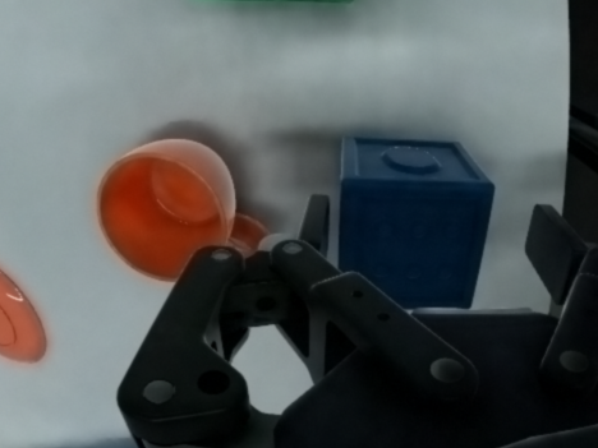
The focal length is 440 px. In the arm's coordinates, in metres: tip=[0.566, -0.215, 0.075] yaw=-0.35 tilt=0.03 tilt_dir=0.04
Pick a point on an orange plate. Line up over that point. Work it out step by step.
Orange plate: at (1, 305)
Where the gripper would land: (416, 177)
Offset right in the image ≈ -0.261 m
Offset up in the image ≈ -0.106 m
Image right, in the arm's axes = (cos(yaw), sin(yaw)) = (cos(-0.35), sin(-0.35)) = (0.939, -0.343)
Image up, in the arm's axes = (-sin(yaw), cos(yaw)) = (0.343, 0.939)
Move = offset right × image right + offset up × image up = -0.261 × (0.939, -0.343) + (-0.106) × (0.343, 0.939) = (-0.281, -0.010) m
New position = tip + move = (0.566, -0.215) + (-0.281, -0.010) = (0.285, -0.225) m
Length of the move = √((-0.281)² + (-0.010)²) = 0.281 m
Lined up before moving (within 0.02 m)? 0.281 ≥ 0.02, so no
